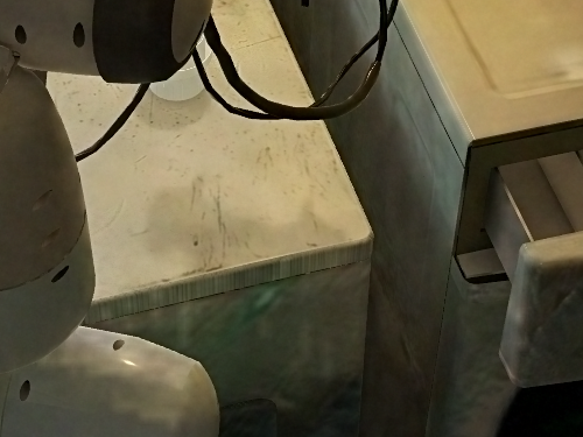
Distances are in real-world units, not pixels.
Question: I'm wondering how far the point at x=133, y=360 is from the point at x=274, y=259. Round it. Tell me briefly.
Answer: Roughly 45 cm in a straight line.

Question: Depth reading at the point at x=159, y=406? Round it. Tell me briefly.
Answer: Estimated at 105 cm.

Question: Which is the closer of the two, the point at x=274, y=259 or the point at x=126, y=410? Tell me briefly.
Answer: the point at x=126, y=410

